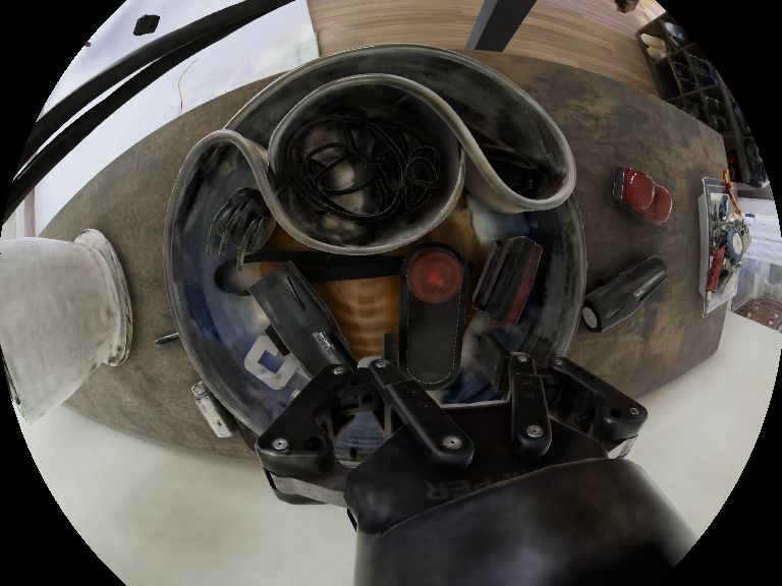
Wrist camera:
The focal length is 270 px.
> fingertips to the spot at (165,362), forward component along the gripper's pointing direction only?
3.0 centimetres
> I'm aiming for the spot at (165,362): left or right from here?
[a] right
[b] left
[b]
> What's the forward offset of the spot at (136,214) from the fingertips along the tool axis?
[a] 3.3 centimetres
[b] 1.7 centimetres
[a]
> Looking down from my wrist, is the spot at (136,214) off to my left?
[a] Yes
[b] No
[a]
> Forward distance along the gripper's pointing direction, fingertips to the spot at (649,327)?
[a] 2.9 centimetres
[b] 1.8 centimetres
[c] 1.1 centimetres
[a]
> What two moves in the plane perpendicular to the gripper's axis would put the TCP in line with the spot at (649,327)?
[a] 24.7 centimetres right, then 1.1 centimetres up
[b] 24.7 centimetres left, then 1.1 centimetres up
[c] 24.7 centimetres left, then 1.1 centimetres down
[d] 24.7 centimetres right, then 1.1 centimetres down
[d]
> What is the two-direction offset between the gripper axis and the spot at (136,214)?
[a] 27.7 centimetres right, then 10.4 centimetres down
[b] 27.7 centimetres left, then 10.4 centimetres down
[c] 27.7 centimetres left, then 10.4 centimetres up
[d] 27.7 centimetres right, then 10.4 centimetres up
[c]
